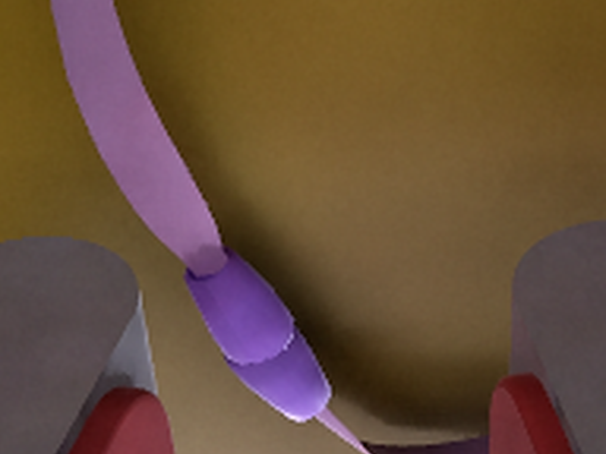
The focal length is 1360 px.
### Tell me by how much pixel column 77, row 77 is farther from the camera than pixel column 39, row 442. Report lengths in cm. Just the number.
2.8

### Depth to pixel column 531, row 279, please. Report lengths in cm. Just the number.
11.0

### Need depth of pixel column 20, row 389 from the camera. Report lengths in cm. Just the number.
10.4

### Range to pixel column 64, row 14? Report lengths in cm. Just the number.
12.1

